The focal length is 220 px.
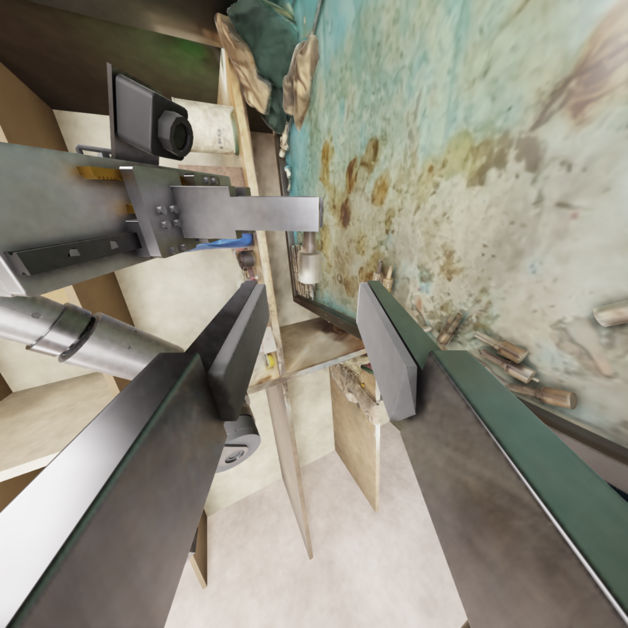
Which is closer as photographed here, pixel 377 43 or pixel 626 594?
pixel 626 594

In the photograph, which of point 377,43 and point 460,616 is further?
point 460,616

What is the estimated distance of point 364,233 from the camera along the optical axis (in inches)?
14.40

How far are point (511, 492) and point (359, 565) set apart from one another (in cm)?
158.4

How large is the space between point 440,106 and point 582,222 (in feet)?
0.57

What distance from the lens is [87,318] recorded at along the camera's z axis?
0.22 metres

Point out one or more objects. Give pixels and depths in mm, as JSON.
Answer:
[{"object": "beige rag", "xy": [257, 94], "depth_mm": 483}, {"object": "stepped cylinder", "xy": [305, 265], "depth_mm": 121}]

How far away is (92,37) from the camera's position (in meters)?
0.46

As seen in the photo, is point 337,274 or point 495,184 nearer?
point 495,184

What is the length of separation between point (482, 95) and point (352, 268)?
26.1 cm

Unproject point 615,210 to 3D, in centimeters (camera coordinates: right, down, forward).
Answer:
(19.7, -6.8, 14.1)

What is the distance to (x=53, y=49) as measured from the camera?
481mm

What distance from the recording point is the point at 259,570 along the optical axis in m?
1.06

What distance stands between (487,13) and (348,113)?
0.20m

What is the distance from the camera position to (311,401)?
1.41 meters

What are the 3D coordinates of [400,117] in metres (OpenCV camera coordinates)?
(0.105, -0.239, 0.263)

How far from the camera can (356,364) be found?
993 mm

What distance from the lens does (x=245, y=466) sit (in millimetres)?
1312
